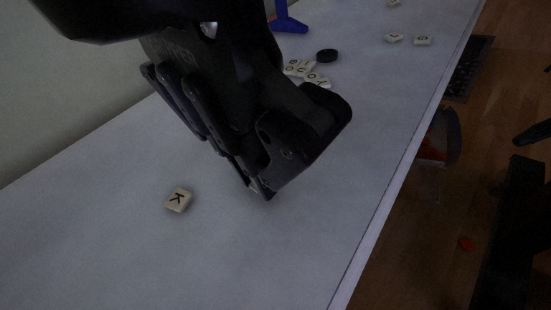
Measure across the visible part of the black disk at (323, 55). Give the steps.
Actual size ≈ 3.1 cm
Endpoints: (315, 55), (337, 55)
Apparent size = 337 - 315 = 22 px
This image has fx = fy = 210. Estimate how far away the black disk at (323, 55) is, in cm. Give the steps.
Distance from the camera = focal length · actual size / apparent size = 210 · 3.1 / 22 = 29.6 cm
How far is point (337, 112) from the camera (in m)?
0.07
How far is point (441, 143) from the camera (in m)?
0.67
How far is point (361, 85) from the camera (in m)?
0.26
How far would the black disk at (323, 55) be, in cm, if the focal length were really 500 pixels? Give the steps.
Distance from the camera = focal length · actual size / apparent size = 500 · 3.1 / 22 = 70.5 cm
